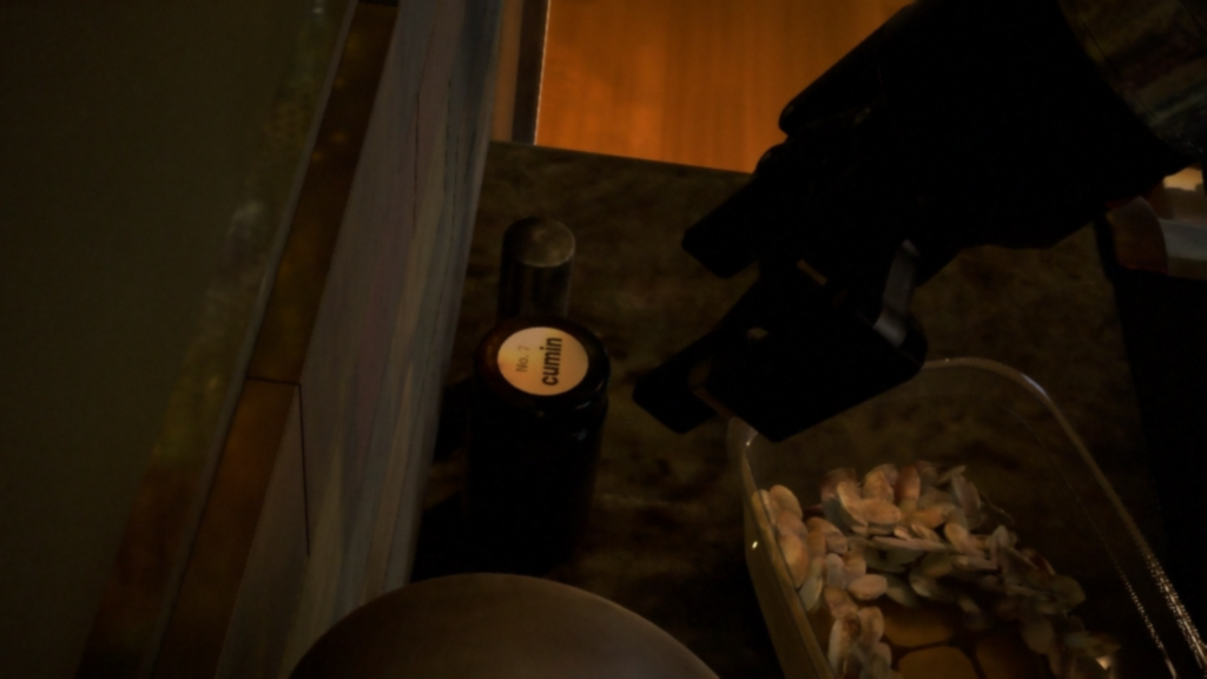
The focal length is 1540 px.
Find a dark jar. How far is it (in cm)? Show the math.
Pixel: (543, 485)
Endpoints: (464, 469), (596, 482)
Span in the image = √((596 - 464)² + (482 - 469)²) = 133 px
True span ≈ 4.7 cm
Distance = focal length · true span / span in the image = 1540 · 4.7 / 133 = 54.4 cm
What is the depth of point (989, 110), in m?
0.369
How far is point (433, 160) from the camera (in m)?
0.438
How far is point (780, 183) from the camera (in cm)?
48.6
